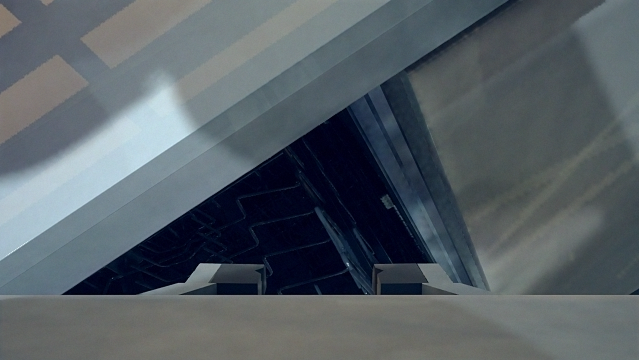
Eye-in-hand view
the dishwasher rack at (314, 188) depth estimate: 42.8 centimeters.
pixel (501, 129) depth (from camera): 37.3 centimeters.
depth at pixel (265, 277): 13.0 centimeters.
